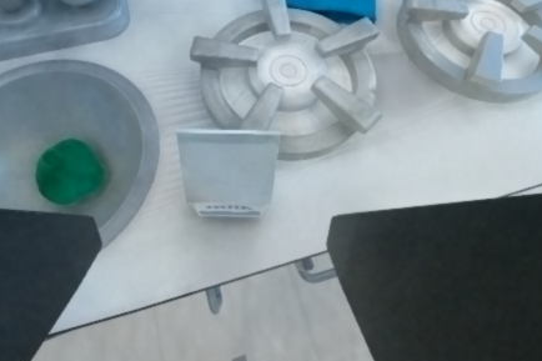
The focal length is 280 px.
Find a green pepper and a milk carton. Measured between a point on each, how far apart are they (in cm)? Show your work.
Green pepper: at (66, 164), depth ≈ 21.5 cm
Milk carton: at (232, 164), depth ≈ 11.1 cm
Gap across the image ≈ 13.2 cm
Depth gap = 21.5 - 11.1 = 10.4 cm
Distance = sqrt(gap across the image^2 + depth gap^2) = sqrt(13.2^2 + 10.4^2) = 16.8 cm
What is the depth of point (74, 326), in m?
0.15
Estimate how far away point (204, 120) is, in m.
0.20
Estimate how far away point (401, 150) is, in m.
0.19
